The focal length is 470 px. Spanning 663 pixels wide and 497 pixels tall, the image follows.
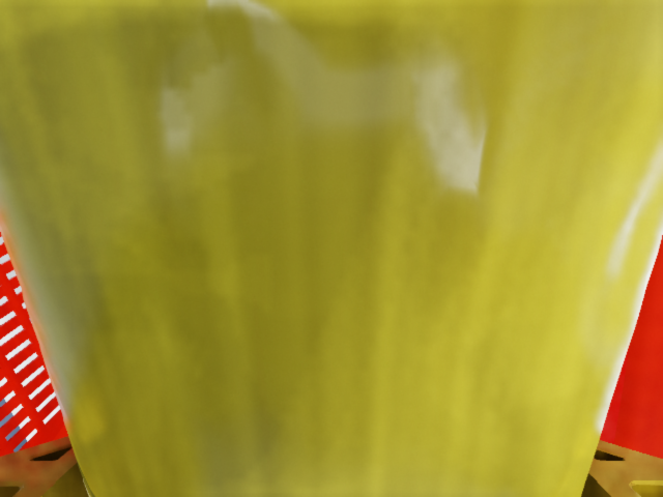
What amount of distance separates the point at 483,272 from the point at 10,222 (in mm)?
47

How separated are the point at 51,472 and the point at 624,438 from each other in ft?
0.436

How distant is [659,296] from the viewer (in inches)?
4.08

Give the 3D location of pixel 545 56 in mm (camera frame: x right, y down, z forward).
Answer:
(16, -14, 35)

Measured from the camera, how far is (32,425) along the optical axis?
20.4cm

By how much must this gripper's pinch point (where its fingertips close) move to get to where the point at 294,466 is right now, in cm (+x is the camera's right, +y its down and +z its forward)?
(-0.4, -1.3, -3.8)

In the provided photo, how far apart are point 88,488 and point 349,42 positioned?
0.069m

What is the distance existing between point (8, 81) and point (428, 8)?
0.034 metres

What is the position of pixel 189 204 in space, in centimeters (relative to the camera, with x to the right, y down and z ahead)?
(-1.2, -0.4, 4.0)

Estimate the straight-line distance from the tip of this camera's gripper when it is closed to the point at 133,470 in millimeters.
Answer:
44

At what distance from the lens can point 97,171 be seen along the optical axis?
40 millimetres

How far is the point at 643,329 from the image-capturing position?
0.356 ft

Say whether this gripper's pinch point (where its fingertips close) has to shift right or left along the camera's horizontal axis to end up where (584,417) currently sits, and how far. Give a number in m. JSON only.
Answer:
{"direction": "right", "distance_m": 0.030}

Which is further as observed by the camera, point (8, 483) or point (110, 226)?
point (8, 483)

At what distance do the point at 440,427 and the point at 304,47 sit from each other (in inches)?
1.62

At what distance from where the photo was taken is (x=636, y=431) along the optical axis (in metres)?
0.121

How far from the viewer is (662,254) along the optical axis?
99 millimetres

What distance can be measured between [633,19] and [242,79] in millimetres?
30

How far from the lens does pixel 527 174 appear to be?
39 millimetres

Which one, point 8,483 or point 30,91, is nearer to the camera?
point 30,91

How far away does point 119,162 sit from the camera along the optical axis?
39mm

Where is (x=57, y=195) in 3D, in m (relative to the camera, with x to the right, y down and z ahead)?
(-0.025, -0.005, 0.042)

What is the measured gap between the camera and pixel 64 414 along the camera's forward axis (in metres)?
0.063
